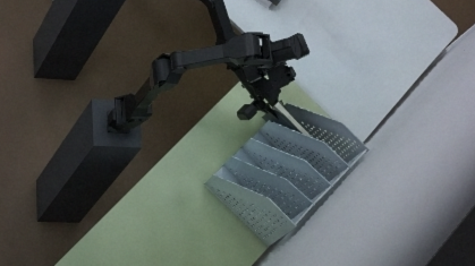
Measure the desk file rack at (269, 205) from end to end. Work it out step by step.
Actual size ≈ 39.2 cm
Edges: (237, 217), (334, 119)
Apparent size = √((334 - 237)² + (217 - 119)²) = 138 px
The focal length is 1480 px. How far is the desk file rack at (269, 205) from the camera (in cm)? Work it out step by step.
Distance = focal length × actual size / apparent size = 1480 × 39.2 / 138 = 420.4 cm
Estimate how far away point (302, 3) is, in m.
4.56
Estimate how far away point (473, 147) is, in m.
2.55
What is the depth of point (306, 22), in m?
4.54
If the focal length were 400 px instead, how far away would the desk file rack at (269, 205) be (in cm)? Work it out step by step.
Distance = focal length × actual size / apparent size = 400 × 39.2 / 138 = 113.6 cm
